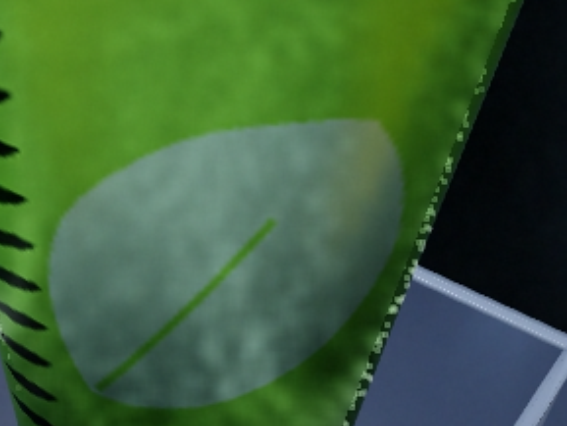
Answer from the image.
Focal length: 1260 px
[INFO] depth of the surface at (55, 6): 3 in
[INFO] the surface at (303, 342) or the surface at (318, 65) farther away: The surface at (303, 342)
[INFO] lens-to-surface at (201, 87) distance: 3 in
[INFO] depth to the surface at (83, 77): 3 in
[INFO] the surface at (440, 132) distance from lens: 3 in
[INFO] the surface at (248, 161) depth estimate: 3 in
